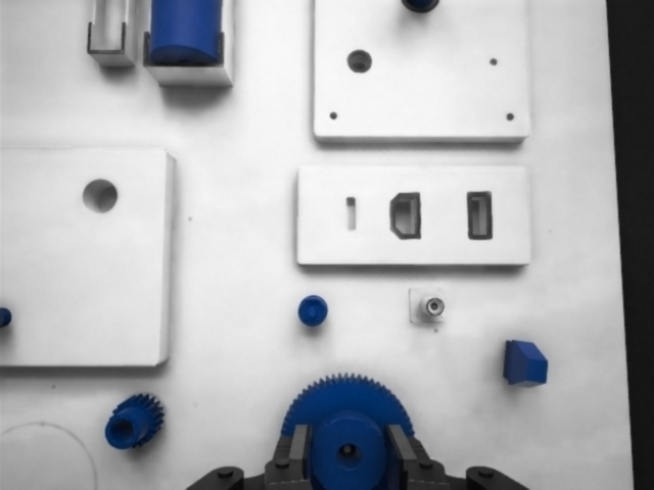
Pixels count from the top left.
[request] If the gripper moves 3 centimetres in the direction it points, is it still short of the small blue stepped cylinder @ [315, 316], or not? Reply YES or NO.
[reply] NO
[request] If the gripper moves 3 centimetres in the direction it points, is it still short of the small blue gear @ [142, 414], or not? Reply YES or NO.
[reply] NO
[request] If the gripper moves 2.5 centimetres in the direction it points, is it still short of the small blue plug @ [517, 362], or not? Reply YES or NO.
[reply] NO
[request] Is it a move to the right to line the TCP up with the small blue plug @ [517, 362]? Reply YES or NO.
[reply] YES
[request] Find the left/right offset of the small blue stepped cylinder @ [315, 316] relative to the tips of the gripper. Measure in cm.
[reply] 1.5 centimetres left
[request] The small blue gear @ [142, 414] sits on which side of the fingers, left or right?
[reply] left
